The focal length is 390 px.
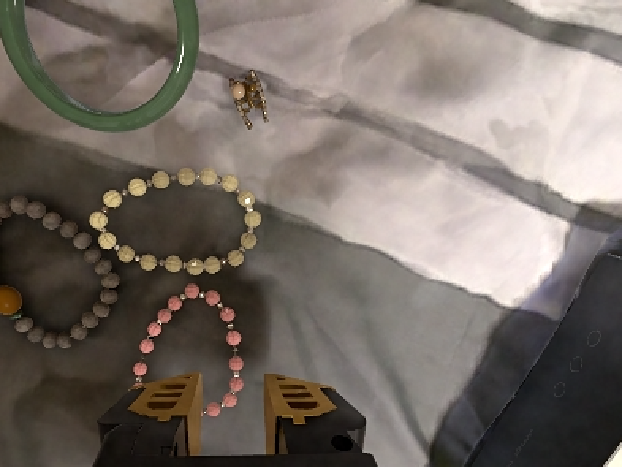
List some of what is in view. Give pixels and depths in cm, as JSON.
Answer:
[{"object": "grey bead bracelet", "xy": [8, 296], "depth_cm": 15.5}, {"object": "pink bead bracelet", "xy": [216, 409], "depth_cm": 18.0}, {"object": "yellow bead bracelet", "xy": [105, 242], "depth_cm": 16.3}, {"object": "small hair clip", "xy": [238, 91], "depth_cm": 16.3}]

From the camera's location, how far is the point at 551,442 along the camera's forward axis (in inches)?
8.14

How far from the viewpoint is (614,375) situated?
19.2cm

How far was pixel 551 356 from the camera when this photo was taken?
0.775 feet

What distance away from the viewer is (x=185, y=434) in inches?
4.27

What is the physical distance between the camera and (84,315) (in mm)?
171

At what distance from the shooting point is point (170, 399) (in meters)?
0.12

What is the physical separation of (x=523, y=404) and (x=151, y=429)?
0.22 m

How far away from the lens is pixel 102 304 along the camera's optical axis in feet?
0.56

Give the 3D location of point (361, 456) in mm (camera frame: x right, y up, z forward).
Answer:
(11, -55, 95)

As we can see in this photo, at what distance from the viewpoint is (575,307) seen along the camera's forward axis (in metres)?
0.24

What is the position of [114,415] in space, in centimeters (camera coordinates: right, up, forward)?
(-6.0, -5.5, 10.3)
